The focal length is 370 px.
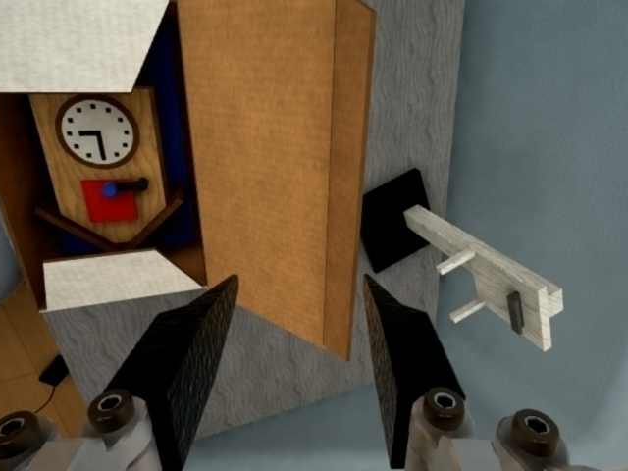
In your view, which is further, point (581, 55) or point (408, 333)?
point (581, 55)

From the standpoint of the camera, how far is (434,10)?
0.40 meters

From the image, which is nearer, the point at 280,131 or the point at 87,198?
the point at 280,131

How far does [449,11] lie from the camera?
40.9 centimetres

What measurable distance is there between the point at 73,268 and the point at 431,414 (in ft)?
0.81

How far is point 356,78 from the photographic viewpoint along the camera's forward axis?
0.15 metres

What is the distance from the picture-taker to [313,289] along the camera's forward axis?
8.67 inches

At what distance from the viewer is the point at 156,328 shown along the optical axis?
8.6 cm

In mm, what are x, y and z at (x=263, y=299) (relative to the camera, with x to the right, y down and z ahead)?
(-34, 43, 253)

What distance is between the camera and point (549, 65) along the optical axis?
1.465ft

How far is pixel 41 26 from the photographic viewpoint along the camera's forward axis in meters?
0.20

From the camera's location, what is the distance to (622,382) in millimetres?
446

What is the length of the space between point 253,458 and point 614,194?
591 mm

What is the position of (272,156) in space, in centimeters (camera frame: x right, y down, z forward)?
(-2.3, -4.4, 20.7)

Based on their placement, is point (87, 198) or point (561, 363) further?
point (561, 363)

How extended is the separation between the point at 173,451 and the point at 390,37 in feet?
1.41

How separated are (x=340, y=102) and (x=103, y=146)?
0.594 ft
